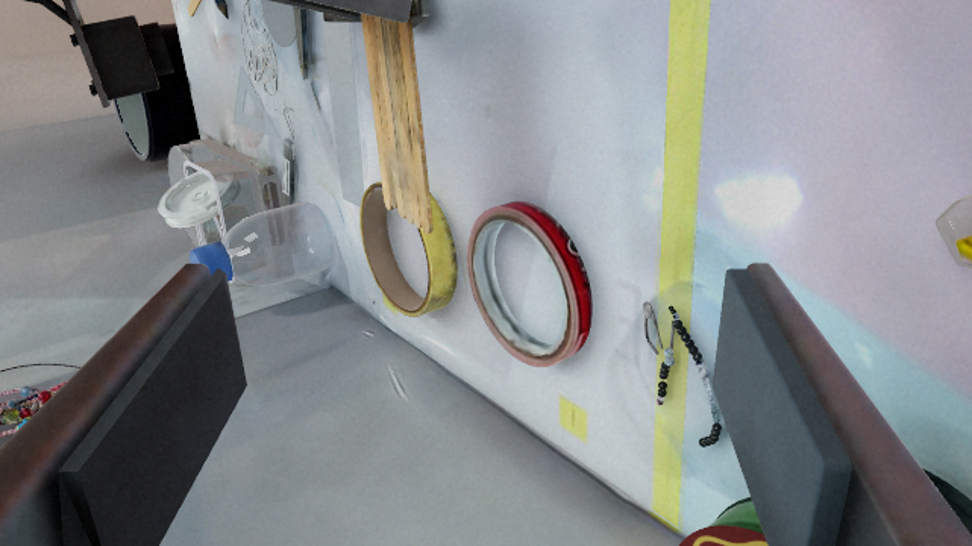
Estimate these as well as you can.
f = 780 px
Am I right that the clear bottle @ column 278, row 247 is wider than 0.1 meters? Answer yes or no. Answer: No.
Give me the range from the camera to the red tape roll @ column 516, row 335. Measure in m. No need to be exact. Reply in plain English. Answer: The camera is separated from the red tape roll @ column 516, row 335 by 0.41 meters.
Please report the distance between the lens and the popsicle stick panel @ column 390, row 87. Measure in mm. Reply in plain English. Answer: The distance from the camera to the popsicle stick panel @ column 390, row 87 is 302 millimeters.
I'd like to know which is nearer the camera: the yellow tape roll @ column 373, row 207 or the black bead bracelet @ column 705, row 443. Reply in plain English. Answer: Between the yellow tape roll @ column 373, row 207 and the black bead bracelet @ column 705, row 443, the one more in the foreground is the black bead bracelet.
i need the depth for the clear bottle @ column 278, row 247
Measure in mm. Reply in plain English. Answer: The camera sees the clear bottle @ column 278, row 247 at a depth of 561 millimeters.
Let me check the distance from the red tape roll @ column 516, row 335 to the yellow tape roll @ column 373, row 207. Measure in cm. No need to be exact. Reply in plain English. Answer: Measured in 3D, the distance from the red tape roll @ column 516, row 335 to the yellow tape roll @ column 373, row 207 is 14 centimeters.
